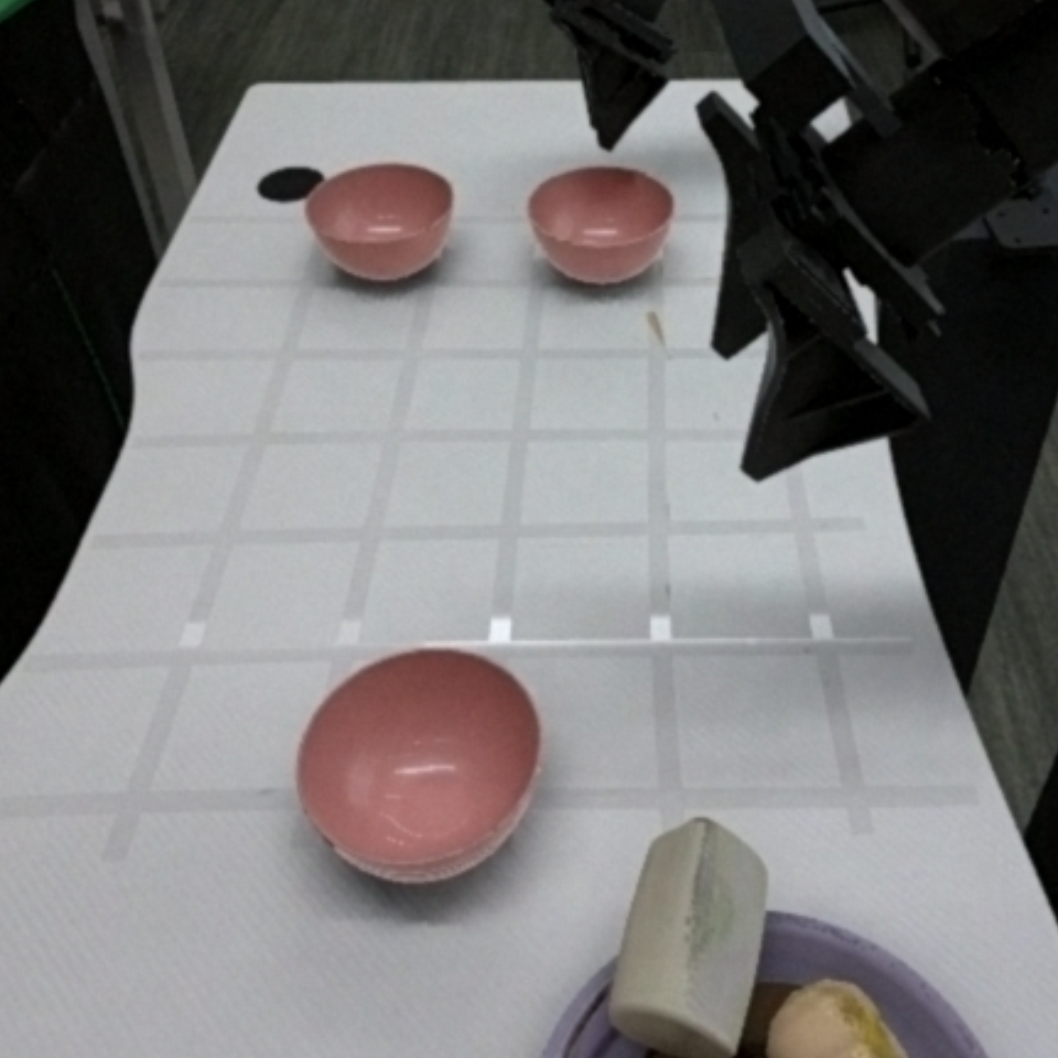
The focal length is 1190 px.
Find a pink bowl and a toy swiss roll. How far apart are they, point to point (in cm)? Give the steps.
Pink bowl: pixel (587, 229), depth ~ 98.6 cm
Toy swiss roll: pixel (695, 916), depth ~ 47.2 cm
Difference across the image ~ 34.4 cm
Depth difference = 98.6 - 47.2 = 51.4 cm
Straight-line distance = sqrt(difference across the image**2 + depth difference**2) = sqrt(34.4**2 + 51.4**2) = 61.8 cm
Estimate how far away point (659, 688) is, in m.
0.66
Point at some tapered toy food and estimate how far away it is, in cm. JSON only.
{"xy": [816, 1051], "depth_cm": 45.6}
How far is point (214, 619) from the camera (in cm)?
69.6
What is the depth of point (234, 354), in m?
0.88
